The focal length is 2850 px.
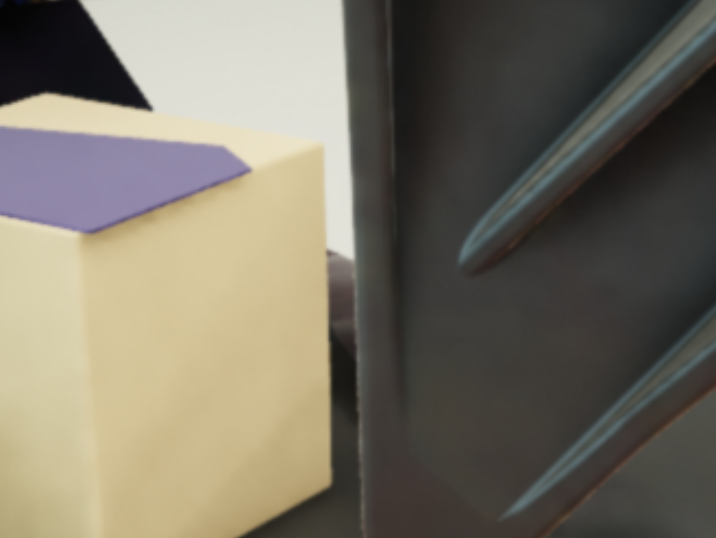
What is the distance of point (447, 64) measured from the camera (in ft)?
0.854

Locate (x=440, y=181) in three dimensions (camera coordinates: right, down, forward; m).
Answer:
(0.008, -0.008, 0.264)

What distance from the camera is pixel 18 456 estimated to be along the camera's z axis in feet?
4.395

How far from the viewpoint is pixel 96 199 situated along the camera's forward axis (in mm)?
1326

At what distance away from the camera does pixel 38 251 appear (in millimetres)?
1297

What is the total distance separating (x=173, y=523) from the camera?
1.370 m

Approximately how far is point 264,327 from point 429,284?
1.139 metres

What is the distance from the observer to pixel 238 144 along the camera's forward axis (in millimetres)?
1419

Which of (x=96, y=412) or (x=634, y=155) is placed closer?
(x=634, y=155)

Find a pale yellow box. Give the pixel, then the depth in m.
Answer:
(25, 393), 1.326 m

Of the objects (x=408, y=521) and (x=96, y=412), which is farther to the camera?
(x=96, y=412)

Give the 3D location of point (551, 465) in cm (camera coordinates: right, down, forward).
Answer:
(1.9, 1.9, 27.2)

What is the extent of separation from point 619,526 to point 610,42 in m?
1.183

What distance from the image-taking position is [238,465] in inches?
55.36

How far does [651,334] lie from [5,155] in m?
1.154

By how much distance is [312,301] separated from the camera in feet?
4.710

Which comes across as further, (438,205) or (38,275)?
(38,275)

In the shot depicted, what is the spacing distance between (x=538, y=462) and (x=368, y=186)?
0.032m
